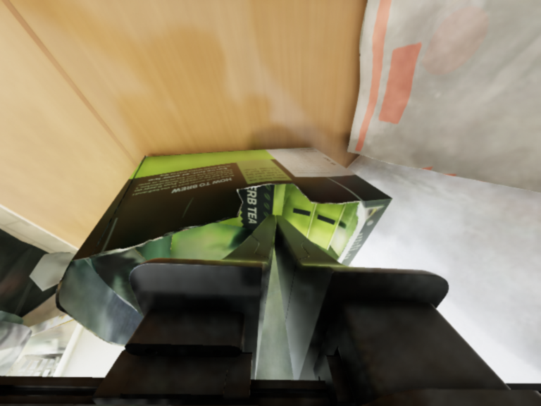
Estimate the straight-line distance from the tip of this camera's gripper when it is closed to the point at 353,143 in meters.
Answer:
0.10

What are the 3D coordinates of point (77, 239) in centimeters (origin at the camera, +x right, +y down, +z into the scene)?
(-15.3, 2.9, 13.0)

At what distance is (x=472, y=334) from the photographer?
0.08 meters

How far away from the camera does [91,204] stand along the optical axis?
117mm

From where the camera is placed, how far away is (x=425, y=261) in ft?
0.34

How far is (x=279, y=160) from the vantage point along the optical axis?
0.11 m

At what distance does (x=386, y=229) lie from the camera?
128 millimetres

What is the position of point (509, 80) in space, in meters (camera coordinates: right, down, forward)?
(0.098, -0.050, 0.067)

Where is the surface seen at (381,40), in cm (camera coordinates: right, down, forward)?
(6.6, -9.7, 9.8)

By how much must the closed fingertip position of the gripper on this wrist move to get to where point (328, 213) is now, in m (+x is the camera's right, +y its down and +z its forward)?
(0.040, -0.005, 0.009)

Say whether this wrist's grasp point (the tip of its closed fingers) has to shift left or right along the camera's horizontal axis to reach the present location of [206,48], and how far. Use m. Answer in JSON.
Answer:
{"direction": "left", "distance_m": 0.037}

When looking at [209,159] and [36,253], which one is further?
[36,253]

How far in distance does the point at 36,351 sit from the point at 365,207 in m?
1.98

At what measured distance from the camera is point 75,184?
10.7 cm

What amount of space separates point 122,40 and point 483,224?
207 mm

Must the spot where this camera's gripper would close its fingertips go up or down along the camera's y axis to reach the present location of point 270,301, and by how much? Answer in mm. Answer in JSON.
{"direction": "down", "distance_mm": 50}

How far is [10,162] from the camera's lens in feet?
0.30

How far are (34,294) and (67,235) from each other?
4.778 feet

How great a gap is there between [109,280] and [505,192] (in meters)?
0.19

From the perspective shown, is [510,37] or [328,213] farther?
[328,213]

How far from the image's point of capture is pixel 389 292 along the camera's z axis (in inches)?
1.50

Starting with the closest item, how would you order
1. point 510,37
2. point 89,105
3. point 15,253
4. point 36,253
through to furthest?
point 510,37 < point 89,105 < point 15,253 < point 36,253

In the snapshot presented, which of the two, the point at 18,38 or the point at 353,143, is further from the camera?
the point at 353,143

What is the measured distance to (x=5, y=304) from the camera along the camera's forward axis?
0.78 metres

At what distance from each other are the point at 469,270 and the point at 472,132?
0.234ft

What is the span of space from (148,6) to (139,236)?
10.3 cm

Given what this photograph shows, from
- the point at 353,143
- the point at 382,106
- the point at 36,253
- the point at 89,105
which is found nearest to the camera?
the point at 89,105
